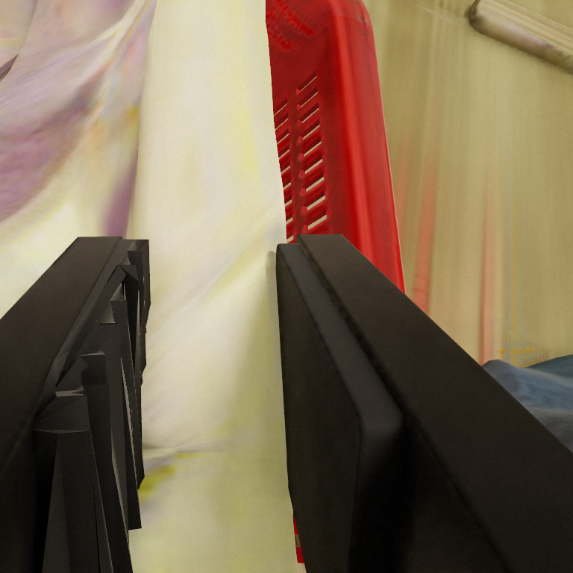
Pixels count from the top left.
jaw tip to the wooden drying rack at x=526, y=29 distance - 420 millimeters
